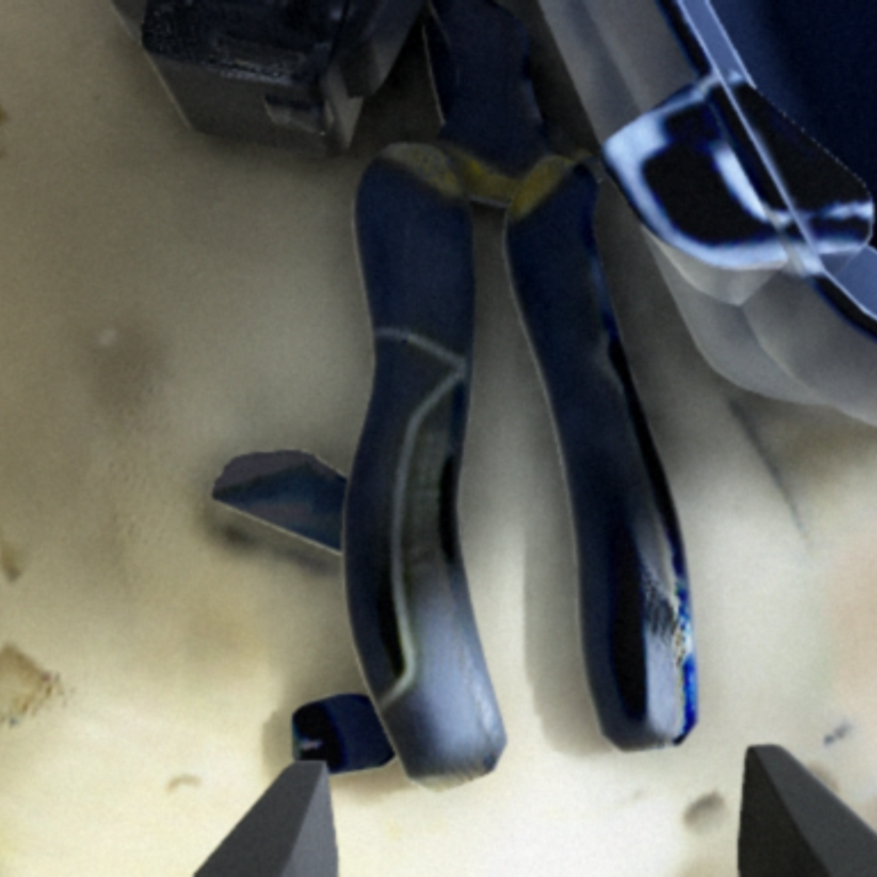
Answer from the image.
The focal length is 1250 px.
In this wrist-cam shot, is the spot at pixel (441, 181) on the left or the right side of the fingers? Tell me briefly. Easy: left.
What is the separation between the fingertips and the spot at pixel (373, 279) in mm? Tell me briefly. 145 mm from the fingertips.
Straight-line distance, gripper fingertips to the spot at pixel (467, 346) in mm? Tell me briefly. It's 137 mm.
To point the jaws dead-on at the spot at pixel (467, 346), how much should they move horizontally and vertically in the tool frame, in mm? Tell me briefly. Move 8 mm left and 17 mm down.
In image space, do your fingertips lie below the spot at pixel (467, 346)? Yes.
